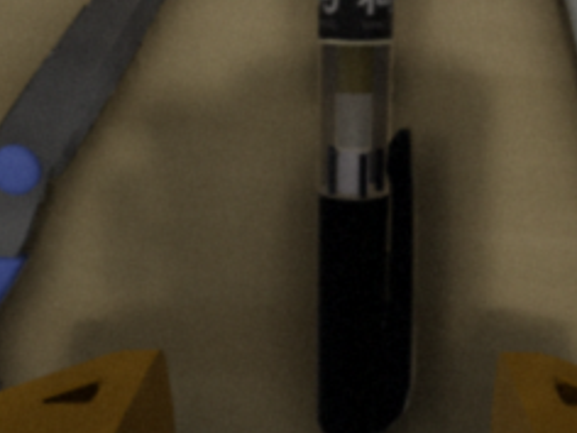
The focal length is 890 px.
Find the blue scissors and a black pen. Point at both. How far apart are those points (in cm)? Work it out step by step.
Blue scissors: pixel (33, 145), depth ≈ 14.9 cm
Black pen: pixel (385, 177), depth ≈ 14.3 cm
Offset in the image plane ≈ 5.9 cm
Depth offset = 14.9 - 14.3 = 0.6 cm
Distance = √(offset in the image plane² + depth offset²) = √(5.9² + 0.6²) = 5.9 cm
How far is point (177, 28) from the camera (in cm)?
14.9
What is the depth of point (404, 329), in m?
0.145
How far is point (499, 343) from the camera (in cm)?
15.7
